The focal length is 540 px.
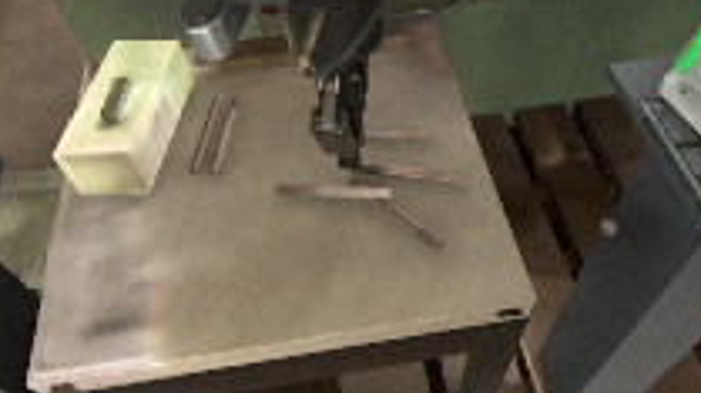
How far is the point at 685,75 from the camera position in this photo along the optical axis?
52.0 centimetres

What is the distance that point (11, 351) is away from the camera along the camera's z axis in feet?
1.912

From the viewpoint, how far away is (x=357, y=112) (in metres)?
0.469

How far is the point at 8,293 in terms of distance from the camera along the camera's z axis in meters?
0.604

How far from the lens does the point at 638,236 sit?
0.642 metres

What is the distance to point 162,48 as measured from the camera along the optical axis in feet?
2.242

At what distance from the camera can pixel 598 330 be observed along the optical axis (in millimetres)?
764

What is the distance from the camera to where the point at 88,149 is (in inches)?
22.83
